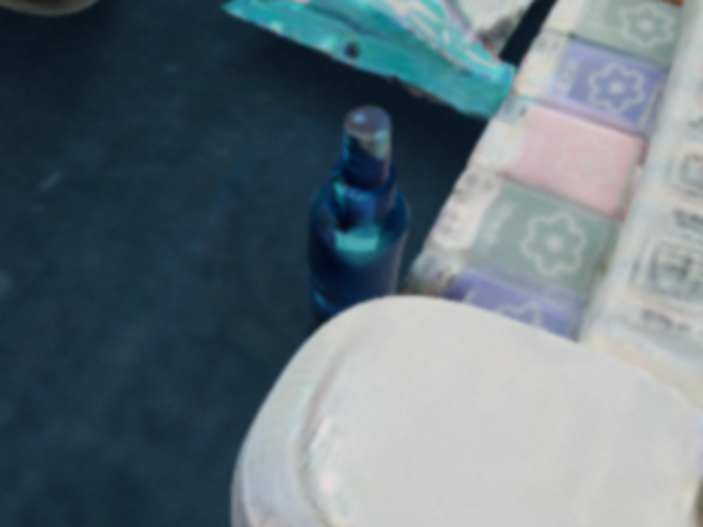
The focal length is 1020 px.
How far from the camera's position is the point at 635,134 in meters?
0.502

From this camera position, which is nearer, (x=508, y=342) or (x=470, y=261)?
(x=508, y=342)

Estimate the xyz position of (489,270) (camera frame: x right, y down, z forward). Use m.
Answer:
(0.062, 0.003, 0.455)

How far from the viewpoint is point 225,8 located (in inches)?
22.70

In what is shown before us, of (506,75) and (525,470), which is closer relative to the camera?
(525,470)

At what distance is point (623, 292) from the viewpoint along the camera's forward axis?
417mm

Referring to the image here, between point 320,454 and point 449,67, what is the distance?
10.76 inches

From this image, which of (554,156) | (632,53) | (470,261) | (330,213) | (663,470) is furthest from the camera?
(632,53)

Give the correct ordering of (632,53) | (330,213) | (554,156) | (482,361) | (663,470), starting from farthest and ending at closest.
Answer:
(632,53) > (554,156) > (330,213) > (482,361) > (663,470)

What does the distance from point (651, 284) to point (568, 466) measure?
129mm

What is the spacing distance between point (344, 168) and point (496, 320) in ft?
0.268

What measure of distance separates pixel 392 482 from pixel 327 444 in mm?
24

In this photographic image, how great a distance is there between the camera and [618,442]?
1.060 ft

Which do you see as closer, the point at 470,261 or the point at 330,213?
the point at 330,213

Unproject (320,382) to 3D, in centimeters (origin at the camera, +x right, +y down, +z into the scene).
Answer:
(-1.0, 3.9, 33.6)

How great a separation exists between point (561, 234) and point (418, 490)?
0.187 meters

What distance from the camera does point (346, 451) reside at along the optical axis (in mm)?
322

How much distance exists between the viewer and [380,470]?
31.9 centimetres

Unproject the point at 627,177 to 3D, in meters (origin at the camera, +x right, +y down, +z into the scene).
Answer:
(0.133, -0.041, 0.484)

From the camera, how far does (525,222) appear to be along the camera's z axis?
0.469 meters

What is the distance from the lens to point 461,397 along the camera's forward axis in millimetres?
332

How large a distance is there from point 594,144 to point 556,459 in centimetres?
22.1

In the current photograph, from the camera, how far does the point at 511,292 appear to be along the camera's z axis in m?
0.447
